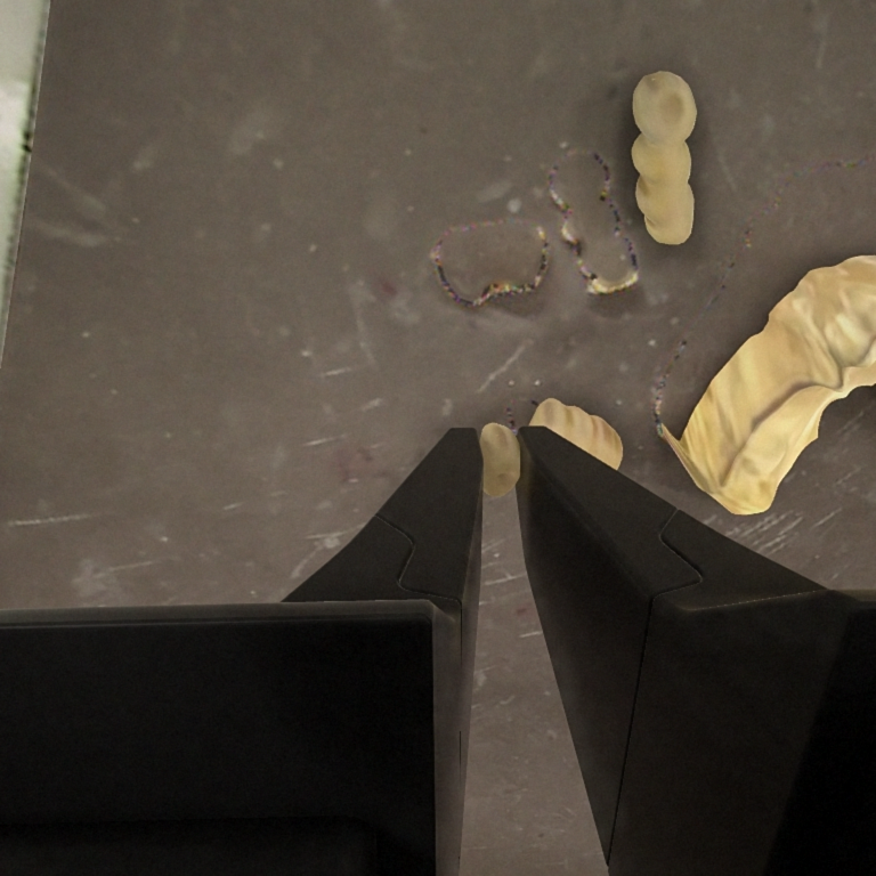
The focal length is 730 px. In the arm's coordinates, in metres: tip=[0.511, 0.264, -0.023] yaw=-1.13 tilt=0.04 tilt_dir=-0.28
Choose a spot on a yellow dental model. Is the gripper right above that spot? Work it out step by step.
Yellow dental model: pixel (786, 388)
Where the gripper would land: (467, 369)
Error right in the image ≈ 0.054 m
Error up in the image ≈ 0.003 m
Image right, in the arm's axes = (cos(yaw), sin(yaw)) = (cos(-1.13), sin(-1.13)) = (0.427, -0.904)
Image up, in the arm's axes = (-sin(yaw), cos(yaw)) = (0.904, 0.427)
Move = error right * image right + error up * image up = 0.054 * (0.427, -0.904) + 0.003 * (0.904, 0.427) = (0.026, -0.048) m
Target = tip + move = (0.511, 0.264) + (0.026, -0.048) = (0.537, 0.216) m
Length of the move = sqrt(0.026^2 + (-0.048)^2) = 0.055 m
Lined up (within 0.02 m)? 0.055 >= 0.02, so no
